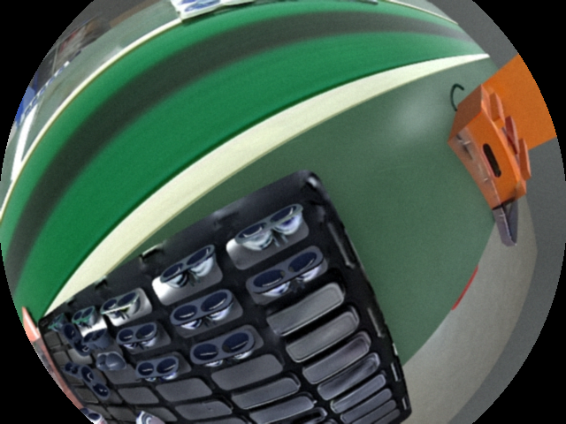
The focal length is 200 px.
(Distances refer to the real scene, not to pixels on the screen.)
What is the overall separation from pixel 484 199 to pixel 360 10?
0.640 metres

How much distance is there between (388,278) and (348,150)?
16.7 cm

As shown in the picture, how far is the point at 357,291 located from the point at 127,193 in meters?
0.283

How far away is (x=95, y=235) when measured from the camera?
0.602 feet

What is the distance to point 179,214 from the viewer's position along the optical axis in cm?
19.8

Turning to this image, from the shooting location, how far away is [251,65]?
24.8cm

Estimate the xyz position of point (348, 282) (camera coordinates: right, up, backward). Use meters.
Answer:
(0.053, -0.057, -0.146)

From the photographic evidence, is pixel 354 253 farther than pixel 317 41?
No

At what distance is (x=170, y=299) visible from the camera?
4.97 inches

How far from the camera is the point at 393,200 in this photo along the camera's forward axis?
223mm

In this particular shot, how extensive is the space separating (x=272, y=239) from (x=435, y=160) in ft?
0.978

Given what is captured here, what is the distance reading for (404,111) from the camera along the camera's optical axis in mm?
256

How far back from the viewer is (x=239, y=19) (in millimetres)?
278

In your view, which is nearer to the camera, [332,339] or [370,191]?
[332,339]

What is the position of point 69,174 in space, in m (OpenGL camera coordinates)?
(-0.375, 0.066, -0.191)

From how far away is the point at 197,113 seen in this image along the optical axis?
225mm

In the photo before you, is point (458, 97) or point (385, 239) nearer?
point (385, 239)
